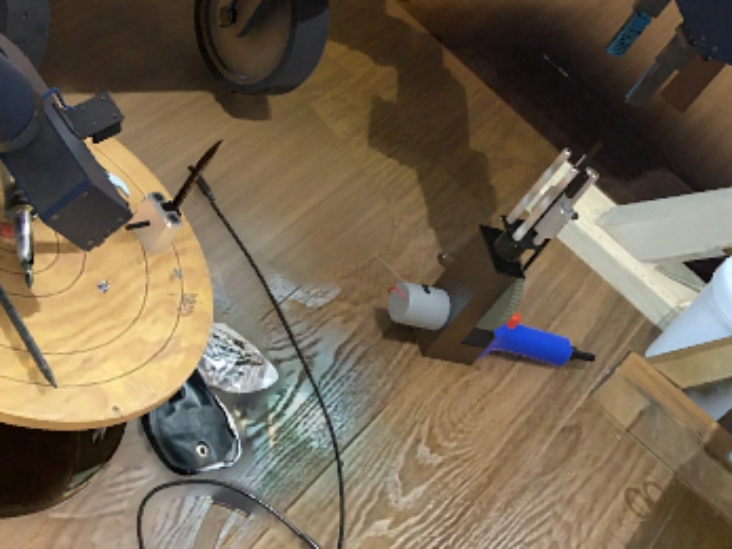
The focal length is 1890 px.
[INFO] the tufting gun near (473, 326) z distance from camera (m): 1.85
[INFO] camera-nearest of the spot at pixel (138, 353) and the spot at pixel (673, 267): spot at pixel (138, 353)
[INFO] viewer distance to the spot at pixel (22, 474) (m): 1.48
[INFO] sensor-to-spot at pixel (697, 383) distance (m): 1.96
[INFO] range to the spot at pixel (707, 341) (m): 1.98
